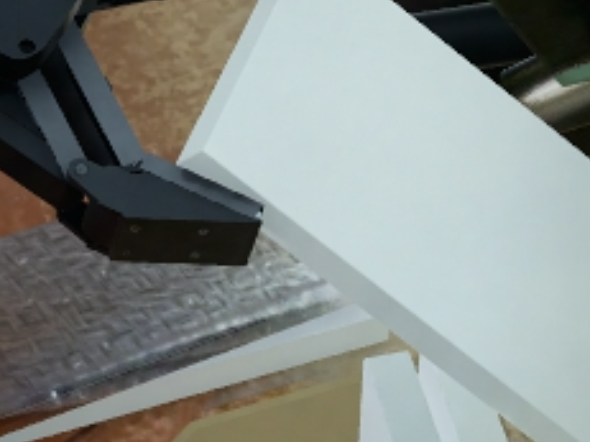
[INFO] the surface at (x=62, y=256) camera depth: 1.68 metres.
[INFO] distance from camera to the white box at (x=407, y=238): 1.29 metres.
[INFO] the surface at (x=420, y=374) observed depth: 1.43 metres.
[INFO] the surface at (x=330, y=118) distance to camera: 1.29 metres.
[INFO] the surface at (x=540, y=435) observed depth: 1.31 metres.
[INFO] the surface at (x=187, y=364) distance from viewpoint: 1.64 metres.
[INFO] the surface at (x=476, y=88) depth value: 1.32 metres.
